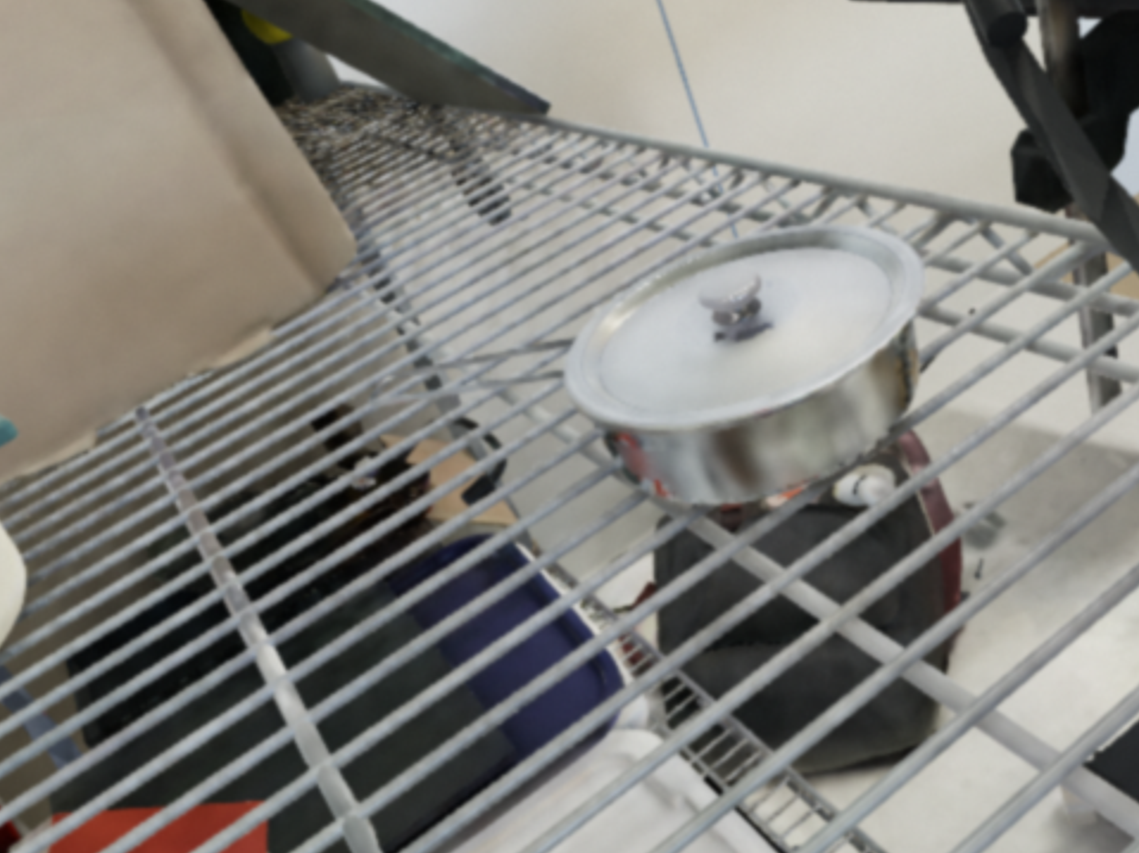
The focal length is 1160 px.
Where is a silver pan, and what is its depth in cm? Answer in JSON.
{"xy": [733, 471], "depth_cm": 28.2}
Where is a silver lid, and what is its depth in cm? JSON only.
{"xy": [771, 314], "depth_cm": 29.9}
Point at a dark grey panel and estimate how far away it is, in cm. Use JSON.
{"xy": [345, 36], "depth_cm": 65.4}
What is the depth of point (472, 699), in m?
0.858
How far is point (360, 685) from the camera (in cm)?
28.5
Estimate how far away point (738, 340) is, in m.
0.294
